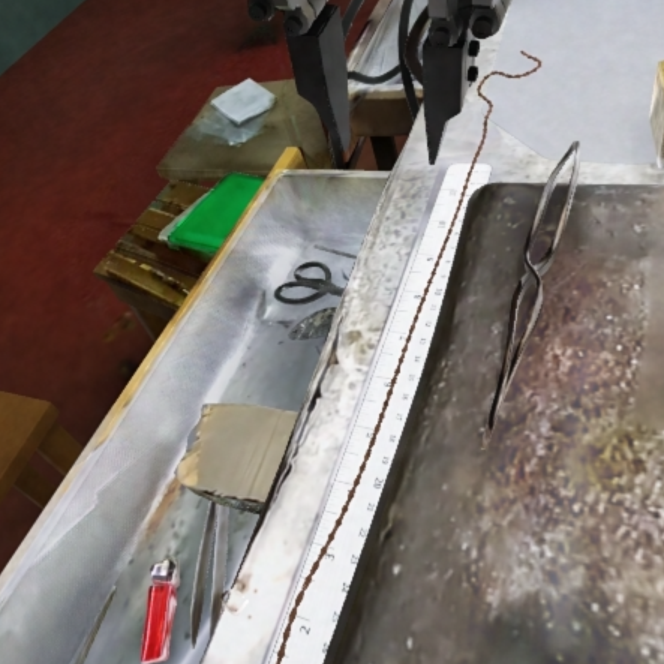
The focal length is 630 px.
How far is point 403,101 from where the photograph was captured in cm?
70.9

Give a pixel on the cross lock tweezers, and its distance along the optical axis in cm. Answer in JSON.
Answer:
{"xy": [502, 385], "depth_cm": 23.0}

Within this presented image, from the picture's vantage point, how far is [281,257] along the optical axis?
27.25 inches

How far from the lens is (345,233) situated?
706mm

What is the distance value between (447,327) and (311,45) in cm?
12.3

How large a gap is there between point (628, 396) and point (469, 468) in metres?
0.06

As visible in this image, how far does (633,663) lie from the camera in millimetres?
177

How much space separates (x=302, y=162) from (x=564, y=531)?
585mm

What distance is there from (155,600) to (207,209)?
0.70 metres

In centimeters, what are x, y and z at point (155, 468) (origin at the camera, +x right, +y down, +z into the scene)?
(-15.5, 11.8, 55.6)

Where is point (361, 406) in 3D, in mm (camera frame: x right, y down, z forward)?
(12, 32, 276)

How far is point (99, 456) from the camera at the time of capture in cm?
49.2

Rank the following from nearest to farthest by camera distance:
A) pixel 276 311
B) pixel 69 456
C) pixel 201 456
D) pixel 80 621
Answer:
1. pixel 201 456
2. pixel 80 621
3. pixel 276 311
4. pixel 69 456

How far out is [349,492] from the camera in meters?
0.25

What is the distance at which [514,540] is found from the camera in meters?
0.21

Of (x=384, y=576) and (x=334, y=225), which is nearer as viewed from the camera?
(x=384, y=576)

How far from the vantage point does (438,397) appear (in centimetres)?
24.7

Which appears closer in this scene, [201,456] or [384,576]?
[384,576]
